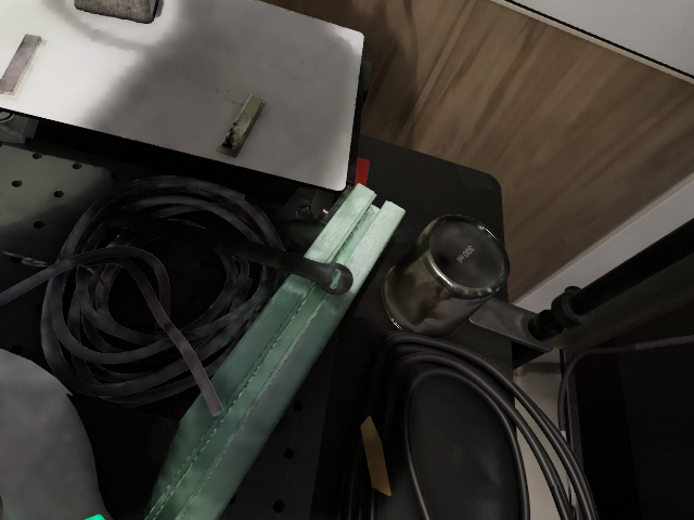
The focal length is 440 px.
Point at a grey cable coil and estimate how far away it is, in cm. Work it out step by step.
Location: (88, 274)
Opposite edges: (131, 407), (151, 176)
Span in pixels = √((151 - 131)² + (407 - 176)²) = 232 px
Physical span ≈ 13.9 cm
Depth = focal length · physical span / span in pixels = 440 · 13.9 / 232 = 26.4 cm
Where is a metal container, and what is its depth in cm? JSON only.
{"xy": [461, 254], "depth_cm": 26.8}
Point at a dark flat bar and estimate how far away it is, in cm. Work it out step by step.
Location: (218, 238)
Opposite edges: (113, 209), (352, 284)
Span in pixels = √((352 - 113)² + (284 - 209)²) = 250 px
Physical span ≈ 14.8 cm
Depth = focal length · physical span / span in pixels = 440 · 14.8 / 250 = 26.0 cm
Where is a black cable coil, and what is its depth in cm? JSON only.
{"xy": [351, 497], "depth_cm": 23.3}
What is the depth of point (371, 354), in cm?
29.2
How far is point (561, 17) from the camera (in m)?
0.598
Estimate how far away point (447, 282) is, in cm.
25.2
